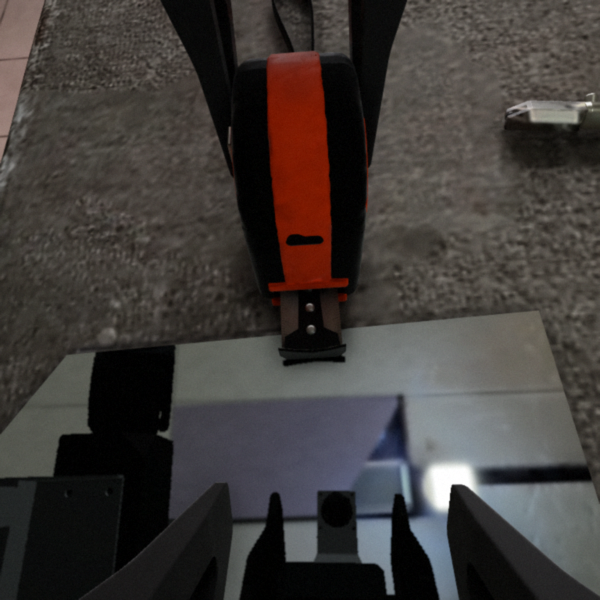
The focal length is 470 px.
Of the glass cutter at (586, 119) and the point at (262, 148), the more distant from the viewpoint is the glass cutter at (586, 119).
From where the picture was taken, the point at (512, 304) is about 18 cm away.
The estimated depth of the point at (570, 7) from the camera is 24 cm.
